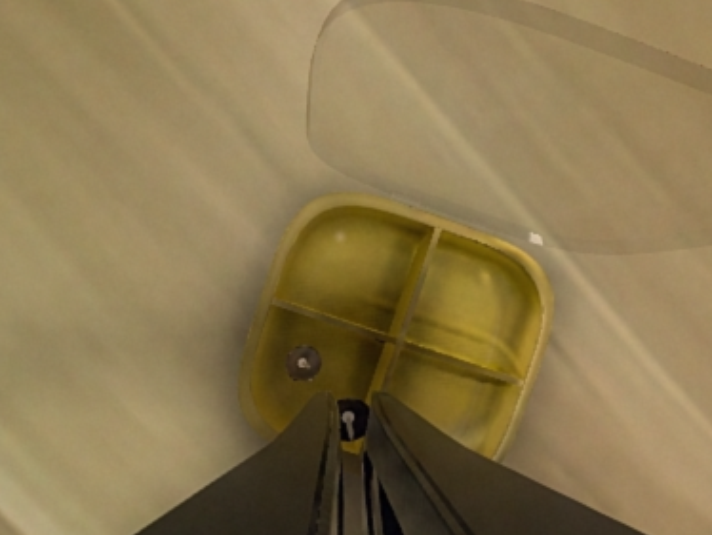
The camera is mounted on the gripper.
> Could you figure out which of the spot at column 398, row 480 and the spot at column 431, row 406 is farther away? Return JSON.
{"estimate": "spot at column 431, row 406"}
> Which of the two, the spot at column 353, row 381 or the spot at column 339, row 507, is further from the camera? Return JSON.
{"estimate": "spot at column 353, row 381"}
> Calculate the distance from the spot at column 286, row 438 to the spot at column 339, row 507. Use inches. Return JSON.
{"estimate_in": 1.1}
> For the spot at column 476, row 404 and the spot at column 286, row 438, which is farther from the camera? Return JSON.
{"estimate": "spot at column 476, row 404"}
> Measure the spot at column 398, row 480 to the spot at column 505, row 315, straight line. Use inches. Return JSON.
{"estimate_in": 3.5}
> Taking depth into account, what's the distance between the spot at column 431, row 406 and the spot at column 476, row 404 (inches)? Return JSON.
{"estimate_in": 0.5}
